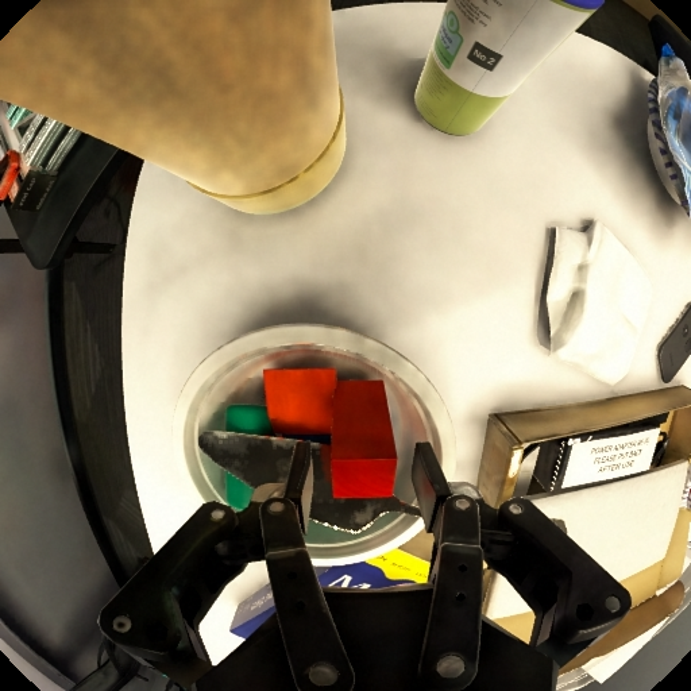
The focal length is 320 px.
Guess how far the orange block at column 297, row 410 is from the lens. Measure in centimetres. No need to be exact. 17 centimetres
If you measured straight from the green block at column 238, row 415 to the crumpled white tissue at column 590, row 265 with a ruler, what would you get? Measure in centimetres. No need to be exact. 25 centimetres
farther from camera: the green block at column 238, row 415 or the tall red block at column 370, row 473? the green block
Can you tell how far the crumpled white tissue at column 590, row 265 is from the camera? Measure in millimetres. 167 millimetres
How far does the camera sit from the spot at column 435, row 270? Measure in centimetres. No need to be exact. 19 centimetres
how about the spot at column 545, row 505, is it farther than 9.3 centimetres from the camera yes
